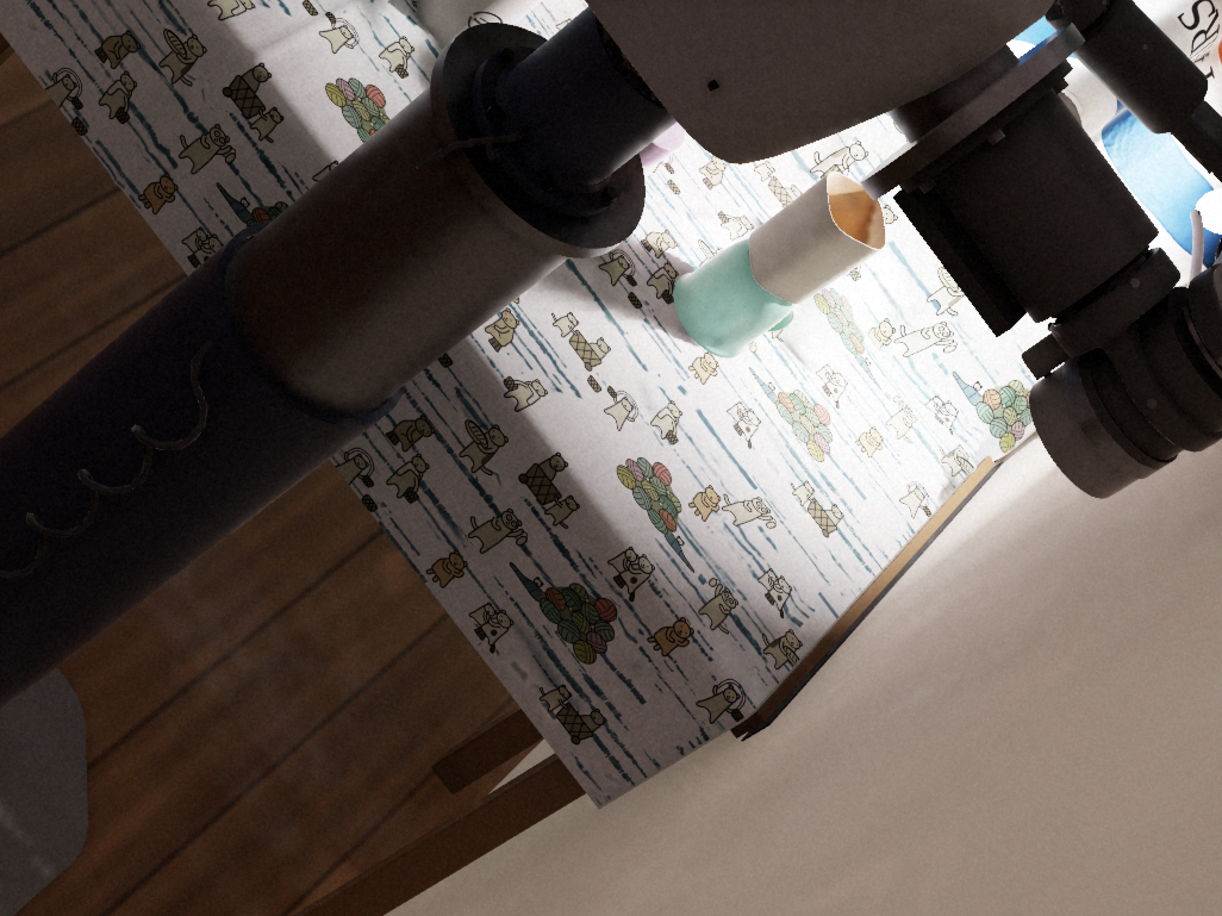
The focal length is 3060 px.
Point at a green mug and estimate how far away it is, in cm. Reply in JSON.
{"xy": [725, 319], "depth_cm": 270.5}
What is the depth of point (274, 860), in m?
3.114
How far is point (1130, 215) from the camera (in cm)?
200.7
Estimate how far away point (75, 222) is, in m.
3.335
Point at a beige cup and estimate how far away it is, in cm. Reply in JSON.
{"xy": [845, 218], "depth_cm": 269.8}
